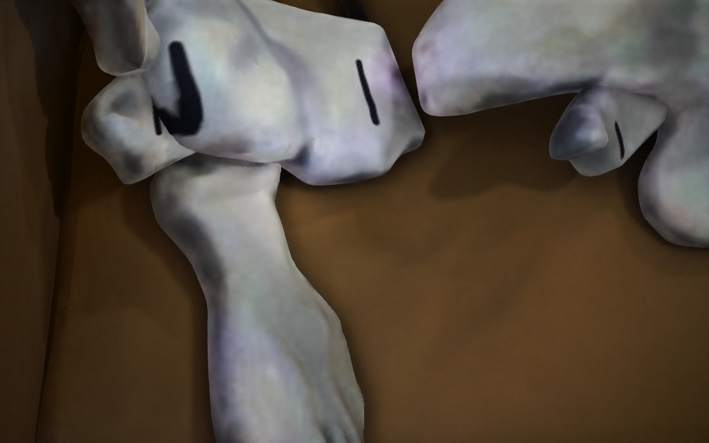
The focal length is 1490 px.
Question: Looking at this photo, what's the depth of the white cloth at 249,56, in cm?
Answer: That's 65.6 cm.

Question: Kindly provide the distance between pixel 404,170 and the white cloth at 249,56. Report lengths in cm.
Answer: It's about 9.4 cm.

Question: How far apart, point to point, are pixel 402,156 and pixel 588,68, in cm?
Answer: About 10.7 cm, straight-line.

